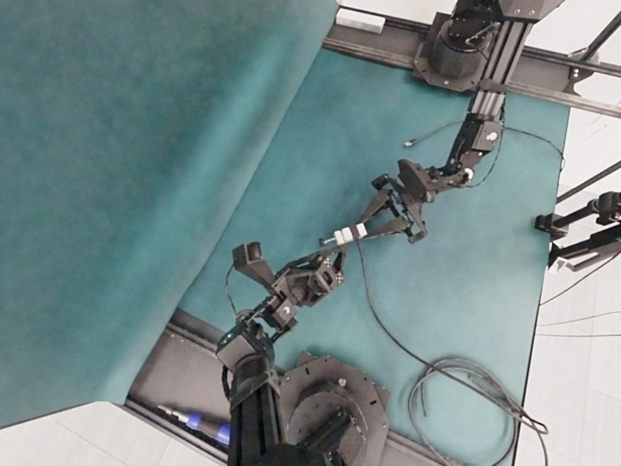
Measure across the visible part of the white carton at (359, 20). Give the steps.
Actual span: about 14.8 cm
Endpoints: (336, 15), (383, 26)
Apparent span = sqrt((383 - 336)^2 + (26 - 15)^2) = 48 px
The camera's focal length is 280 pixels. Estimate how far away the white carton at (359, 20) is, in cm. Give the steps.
Distance from the camera = focal length * actual span / apparent span = 280 * 14.8 / 48 = 86.3 cm
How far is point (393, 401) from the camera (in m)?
0.538
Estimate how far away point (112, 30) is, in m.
0.329
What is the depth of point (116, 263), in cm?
45.6
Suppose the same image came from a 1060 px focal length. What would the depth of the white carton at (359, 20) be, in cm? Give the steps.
Distance from the camera = focal length * actual span / apparent span = 1060 * 14.8 / 48 = 326.8 cm
